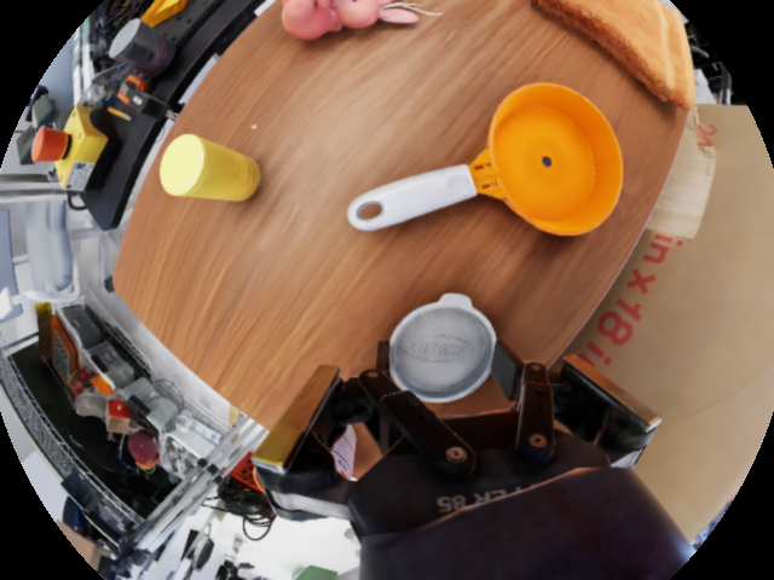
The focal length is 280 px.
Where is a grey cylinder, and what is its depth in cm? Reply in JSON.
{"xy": [160, 69], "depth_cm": 14.7}
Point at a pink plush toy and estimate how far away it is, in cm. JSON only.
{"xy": [350, 13], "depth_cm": 10.6}
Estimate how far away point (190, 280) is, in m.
0.167
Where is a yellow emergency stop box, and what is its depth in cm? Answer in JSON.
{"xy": [92, 174], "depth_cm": 16.8}
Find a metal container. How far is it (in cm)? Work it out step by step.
Pixel: (452, 338)
Edges: (393, 378), (492, 325)
Size in the image = sqrt((492 - 393)^2 + (378 - 325)^2) = 112 px
Physical size ≈ 6.5 cm
Depth = focal length * physical size / size in the image = 280 * 6.5 / 112 = 16.2 cm
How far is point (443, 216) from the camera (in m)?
0.158
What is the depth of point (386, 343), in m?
0.153
